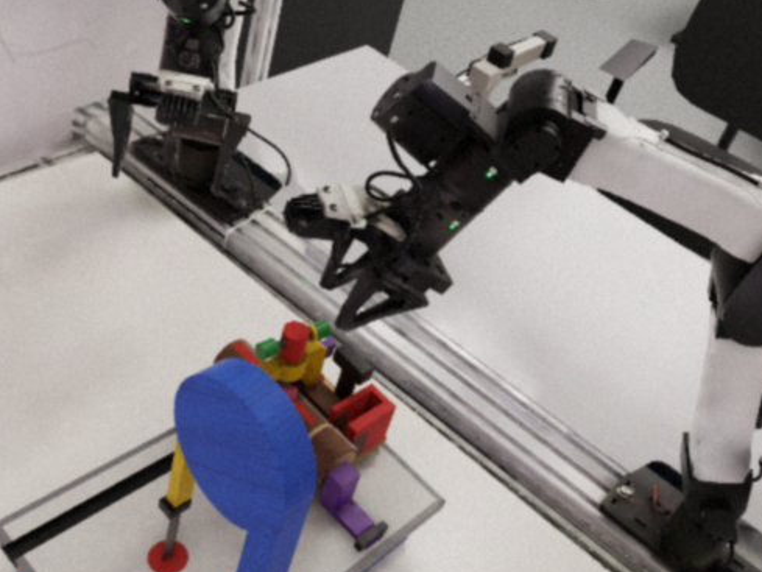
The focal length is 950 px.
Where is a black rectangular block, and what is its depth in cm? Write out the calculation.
Pixel: (349, 376)
Edge pixels: (331, 357), (358, 384)
Apparent size = sqrt((358 - 331)**2 + (384 - 357)**2) = 38 px
True size ~ 4.0 cm
Distance from the camera = focal length * true size / apparent size = 950 * 4.0 / 38 = 100.0 cm
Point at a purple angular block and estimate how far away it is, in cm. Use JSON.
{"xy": [332, 494], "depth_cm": 88.3}
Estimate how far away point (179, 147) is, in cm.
128.3
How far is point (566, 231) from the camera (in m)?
1.495
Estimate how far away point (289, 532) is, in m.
0.671
